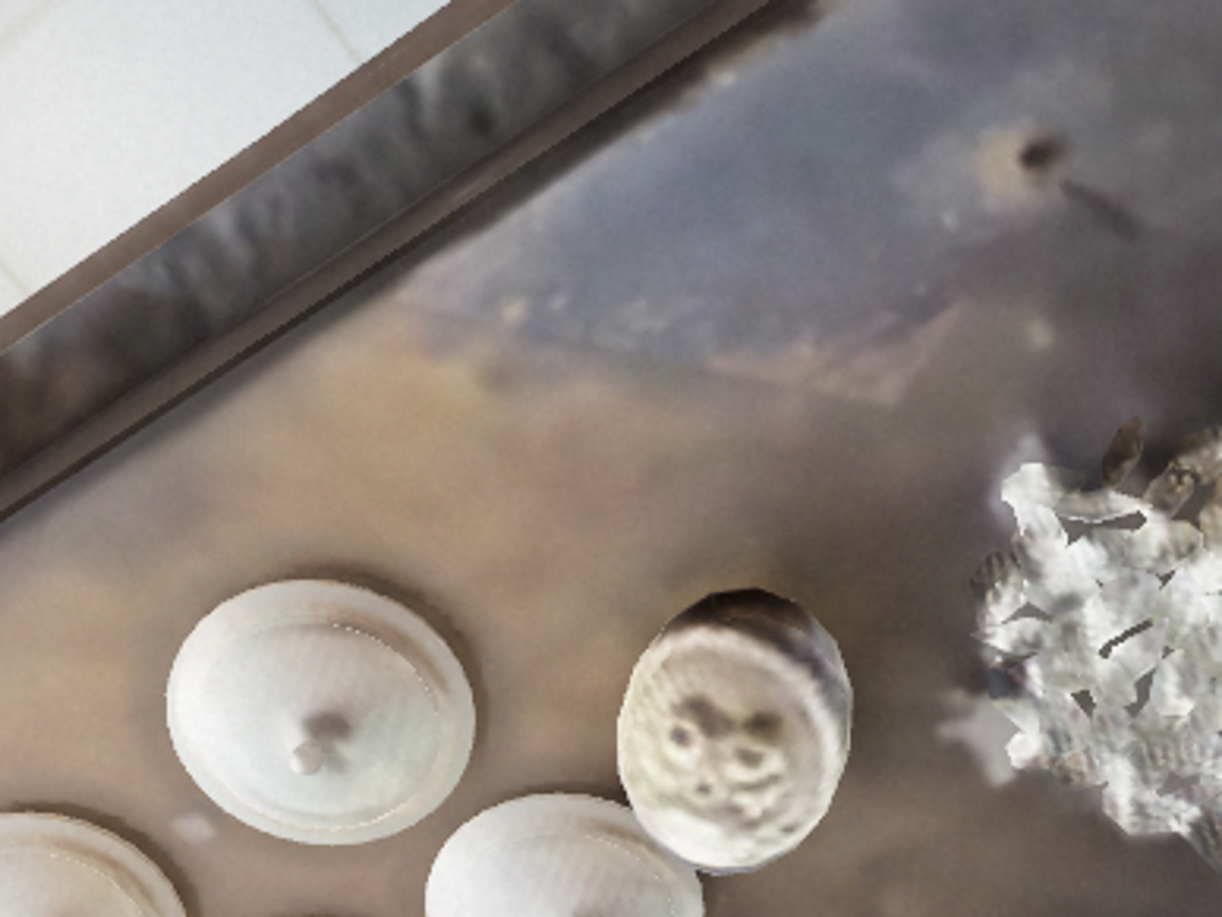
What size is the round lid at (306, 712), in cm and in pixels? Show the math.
Real size ~ 2.9 cm
Endpoints: (166, 712), (474, 712)
Size in the image = 474 - 166 = 308 px
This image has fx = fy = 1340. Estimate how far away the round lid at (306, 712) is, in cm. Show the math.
Distance from the camera = focal length * real size / size in the image = 1340 * 2.9 / 308 = 12.6 cm
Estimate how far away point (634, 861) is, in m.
0.127
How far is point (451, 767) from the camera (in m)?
0.126
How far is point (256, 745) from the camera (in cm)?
12.2
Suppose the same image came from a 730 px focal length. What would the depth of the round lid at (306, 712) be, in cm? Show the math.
Distance from the camera = focal length * real size / size in the image = 730 * 2.9 / 308 = 6.9 cm
